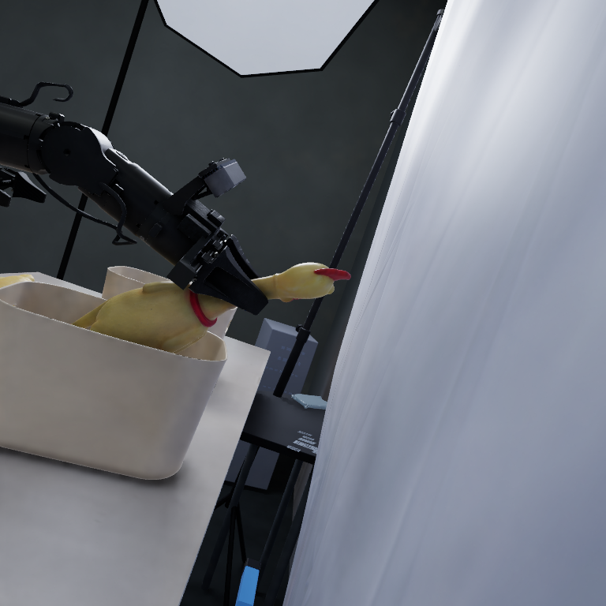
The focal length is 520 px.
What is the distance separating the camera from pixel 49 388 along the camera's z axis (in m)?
0.51

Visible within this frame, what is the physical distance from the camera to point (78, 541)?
1.400 ft

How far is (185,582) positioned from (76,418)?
0.20 meters

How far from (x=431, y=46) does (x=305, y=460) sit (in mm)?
1131

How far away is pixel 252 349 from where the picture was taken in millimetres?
1442

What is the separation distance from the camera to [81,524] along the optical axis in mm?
450

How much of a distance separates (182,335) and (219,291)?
0.07 m

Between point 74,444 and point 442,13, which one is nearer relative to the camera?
point 74,444

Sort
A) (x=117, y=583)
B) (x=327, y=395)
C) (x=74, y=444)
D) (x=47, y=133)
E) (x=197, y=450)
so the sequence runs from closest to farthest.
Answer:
(x=117, y=583)
(x=47, y=133)
(x=74, y=444)
(x=197, y=450)
(x=327, y=395)

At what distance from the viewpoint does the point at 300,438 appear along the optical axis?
4.032 ft

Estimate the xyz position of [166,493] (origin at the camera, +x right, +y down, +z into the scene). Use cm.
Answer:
(-14.3, 20.1, 54.7)

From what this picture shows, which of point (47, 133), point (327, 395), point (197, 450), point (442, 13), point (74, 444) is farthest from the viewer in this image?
point (327, 395)

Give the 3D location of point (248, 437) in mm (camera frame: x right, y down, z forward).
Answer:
(-121, 297, 1146)

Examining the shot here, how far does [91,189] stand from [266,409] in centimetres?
96.1

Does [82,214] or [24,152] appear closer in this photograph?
[24,152]

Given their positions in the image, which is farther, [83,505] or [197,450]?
[197,450]

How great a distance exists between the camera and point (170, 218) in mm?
504

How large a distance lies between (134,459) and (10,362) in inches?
6.08

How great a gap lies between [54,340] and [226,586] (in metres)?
1.21

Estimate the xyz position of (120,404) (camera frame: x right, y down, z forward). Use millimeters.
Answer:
(-184, 102, 522)

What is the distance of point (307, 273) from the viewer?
0.52 meters

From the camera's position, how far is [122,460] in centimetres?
53.6

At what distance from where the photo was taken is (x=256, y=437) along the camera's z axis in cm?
114.6
